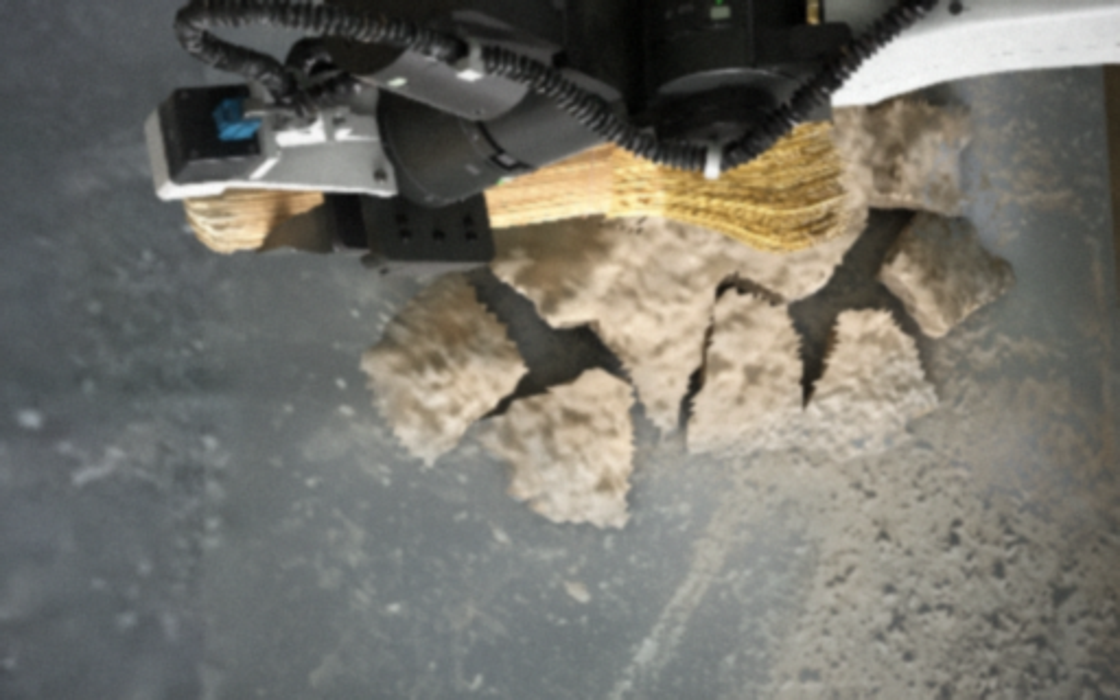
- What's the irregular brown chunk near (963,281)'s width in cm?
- 5.2 centimetres.
